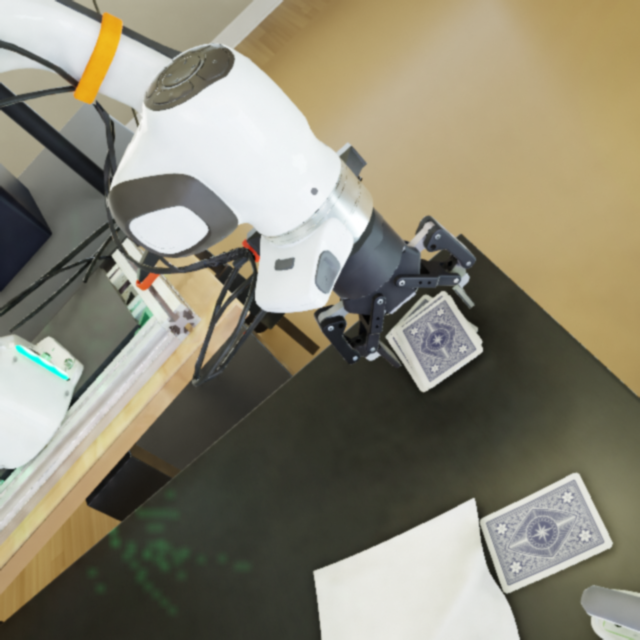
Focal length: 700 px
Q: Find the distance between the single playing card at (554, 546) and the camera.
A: 52.0 cm.
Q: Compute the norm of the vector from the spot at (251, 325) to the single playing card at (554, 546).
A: 30.3 cm.
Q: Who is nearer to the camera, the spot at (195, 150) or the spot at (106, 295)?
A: The spot at (195, 150).
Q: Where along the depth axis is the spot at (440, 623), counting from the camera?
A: 52.9 cm.
